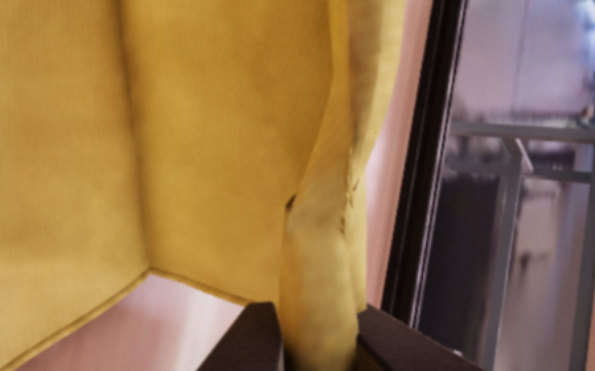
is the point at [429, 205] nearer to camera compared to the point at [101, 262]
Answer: No.
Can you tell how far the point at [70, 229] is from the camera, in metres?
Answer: 0.192
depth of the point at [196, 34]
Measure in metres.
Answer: 0.185
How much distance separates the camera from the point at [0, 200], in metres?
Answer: 0.170
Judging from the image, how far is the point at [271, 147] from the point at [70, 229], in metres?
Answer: 0.060
